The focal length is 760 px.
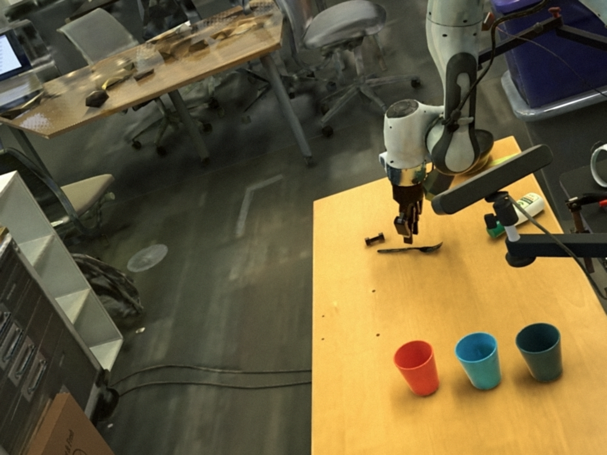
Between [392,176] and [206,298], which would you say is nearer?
[392,176]

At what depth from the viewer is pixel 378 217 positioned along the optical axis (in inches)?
80.85

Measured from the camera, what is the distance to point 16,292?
2.58 m

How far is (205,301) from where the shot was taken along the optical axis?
136.88 inches

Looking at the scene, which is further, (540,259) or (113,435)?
(113,435)

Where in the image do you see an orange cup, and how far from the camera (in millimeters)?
(422, 377), 1421 millimeters

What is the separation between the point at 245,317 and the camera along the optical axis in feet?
10.67

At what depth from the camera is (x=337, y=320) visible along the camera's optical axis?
1753mm

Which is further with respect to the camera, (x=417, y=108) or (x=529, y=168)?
(x=417, y=108)

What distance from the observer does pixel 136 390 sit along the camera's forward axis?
3.11 m

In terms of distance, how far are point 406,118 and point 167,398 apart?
1.82 meters

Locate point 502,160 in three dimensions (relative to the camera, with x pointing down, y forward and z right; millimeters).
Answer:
(-180, 2055, 538)

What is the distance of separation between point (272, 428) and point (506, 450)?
145.5 cm

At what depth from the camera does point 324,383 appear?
1592mm

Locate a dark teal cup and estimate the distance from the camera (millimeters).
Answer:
[533, 339], 1397 millimeters

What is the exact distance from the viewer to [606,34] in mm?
2542

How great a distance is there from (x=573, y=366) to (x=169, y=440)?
1790mm

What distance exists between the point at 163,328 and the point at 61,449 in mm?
1051

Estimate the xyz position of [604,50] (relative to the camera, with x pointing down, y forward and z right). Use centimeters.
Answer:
(-41.3, 177.1, 69.9)

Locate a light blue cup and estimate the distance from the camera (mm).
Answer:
(472, 346), 1434 mm
